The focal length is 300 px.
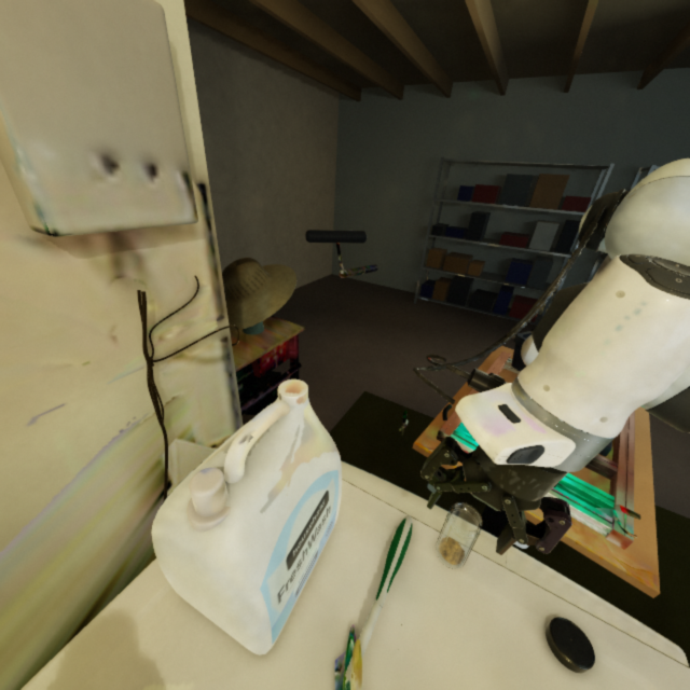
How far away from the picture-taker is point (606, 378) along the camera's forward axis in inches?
8.78

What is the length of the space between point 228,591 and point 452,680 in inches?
11.87

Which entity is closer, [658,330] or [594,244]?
[658,330]

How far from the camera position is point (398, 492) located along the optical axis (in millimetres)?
571

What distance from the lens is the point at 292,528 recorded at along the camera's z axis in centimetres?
32.9

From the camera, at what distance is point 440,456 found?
0.351m

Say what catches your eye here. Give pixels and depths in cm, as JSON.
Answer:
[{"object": "black round cap", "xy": [564, 647], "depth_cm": 37.9}, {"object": "scrub brush", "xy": [345, 671], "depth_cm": 34.3}, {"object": "clear cylindrical container", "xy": [467, 520], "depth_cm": 46.0}, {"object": "white detergent jug", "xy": [209, 540], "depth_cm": 29.1}, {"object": "white appliance", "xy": [631, 626], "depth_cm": 41.3}]

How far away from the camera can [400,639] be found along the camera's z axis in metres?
0.388

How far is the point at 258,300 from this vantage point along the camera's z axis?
1117mm

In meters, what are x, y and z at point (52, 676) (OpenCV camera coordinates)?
(-0.333, 0.377, 0.341)

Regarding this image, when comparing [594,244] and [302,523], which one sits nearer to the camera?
[302,523]

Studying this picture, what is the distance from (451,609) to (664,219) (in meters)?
0.577

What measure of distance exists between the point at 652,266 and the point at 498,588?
476 millimetres

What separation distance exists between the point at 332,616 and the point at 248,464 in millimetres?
255

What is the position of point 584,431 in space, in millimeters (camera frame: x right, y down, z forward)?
(195, 70, 243)

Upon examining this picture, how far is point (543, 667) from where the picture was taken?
37.4cm

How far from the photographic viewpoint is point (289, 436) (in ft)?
1.241

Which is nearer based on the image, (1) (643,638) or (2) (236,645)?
(2) (236,645)
